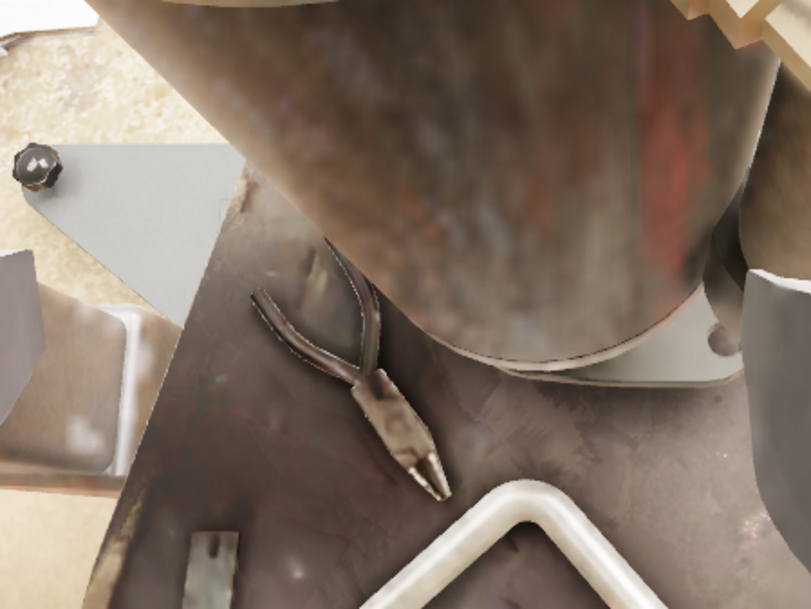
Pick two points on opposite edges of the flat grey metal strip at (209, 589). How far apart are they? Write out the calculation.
Actual size ≈ 2.4 cm
Opposite edges: (184, 586), (234, 592)
Size in the image = √((234 - 184)² + (592 - 586)²) = 50 px
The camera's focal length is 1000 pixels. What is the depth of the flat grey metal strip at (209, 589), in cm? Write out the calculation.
Distance = focal length × actual size / size in the image = 1000 × 2.4 / 50 = 48.0 cm
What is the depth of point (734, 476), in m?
0.41
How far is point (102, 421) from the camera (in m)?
0.60
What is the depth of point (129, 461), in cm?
61.5
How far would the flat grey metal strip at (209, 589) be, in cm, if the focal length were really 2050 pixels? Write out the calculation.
Distance = focal length × actual size / size in the image = 2050 × 2.4 / 50 = 98.4 cm
